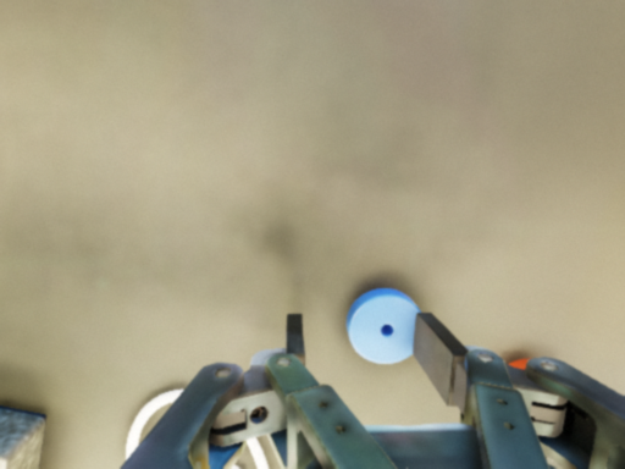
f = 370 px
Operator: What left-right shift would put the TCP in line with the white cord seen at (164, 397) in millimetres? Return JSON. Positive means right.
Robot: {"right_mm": -92}
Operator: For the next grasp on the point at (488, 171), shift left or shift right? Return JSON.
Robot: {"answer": "right"}
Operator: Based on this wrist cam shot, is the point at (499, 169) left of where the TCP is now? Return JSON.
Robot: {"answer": false}
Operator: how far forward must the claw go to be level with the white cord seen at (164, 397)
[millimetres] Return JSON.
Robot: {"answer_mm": 8}
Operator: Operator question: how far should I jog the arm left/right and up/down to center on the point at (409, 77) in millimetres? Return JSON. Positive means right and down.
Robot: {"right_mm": 21, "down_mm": -110}
